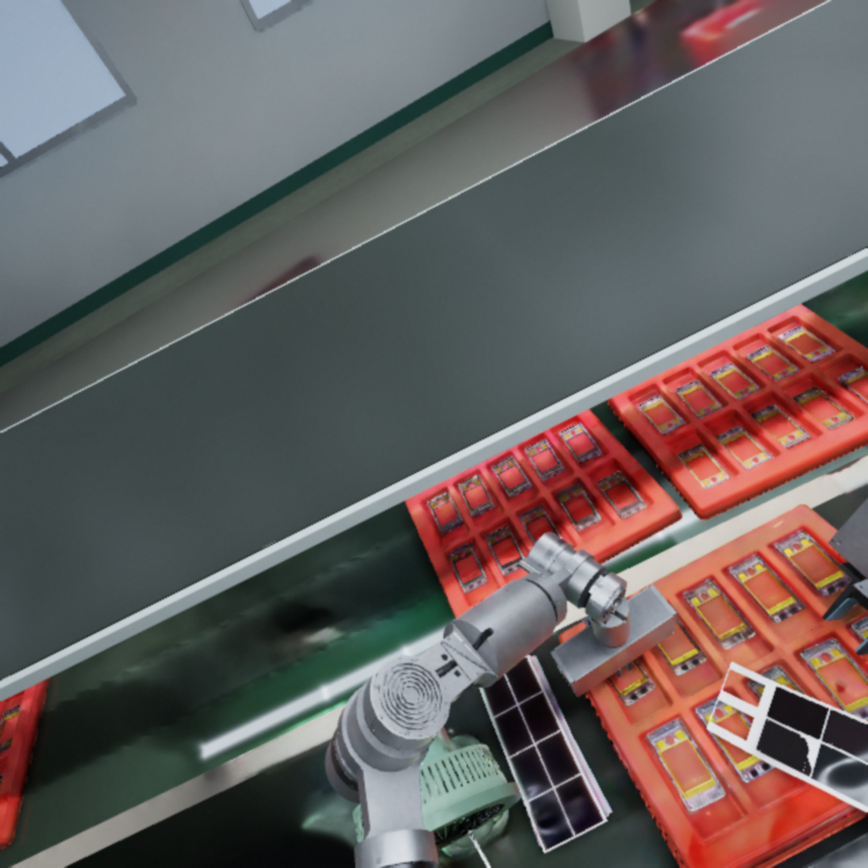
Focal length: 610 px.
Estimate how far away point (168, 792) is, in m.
1.038
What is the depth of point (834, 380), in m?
1.087
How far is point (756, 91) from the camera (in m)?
0.880
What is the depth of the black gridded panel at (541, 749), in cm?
86.6
